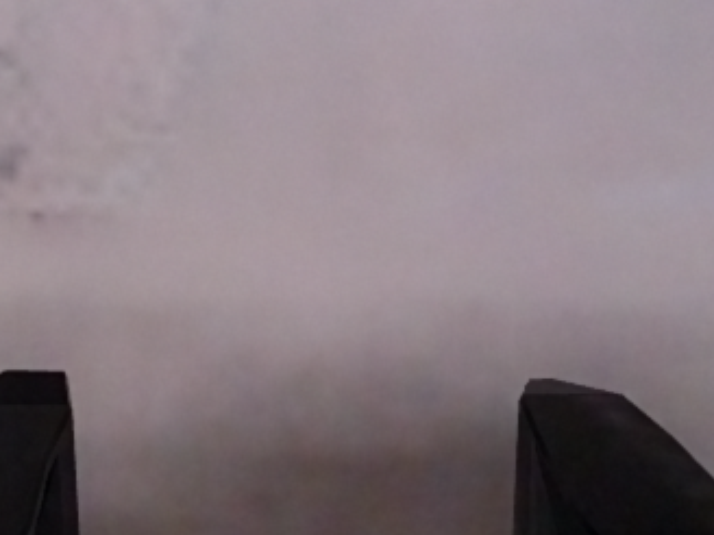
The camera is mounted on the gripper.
* **range delta pixel x=9, y=294 minus pixel x=567, y=425:** 5 cm
* **pixel x=99, y=357 distance from viewpoint:** 18 cm
* **pixel x=9, y=294 to pixel x=567, y=425 dist:** 7 cm
* **pixel x=638, y=238 distance from lens:** 17 cm
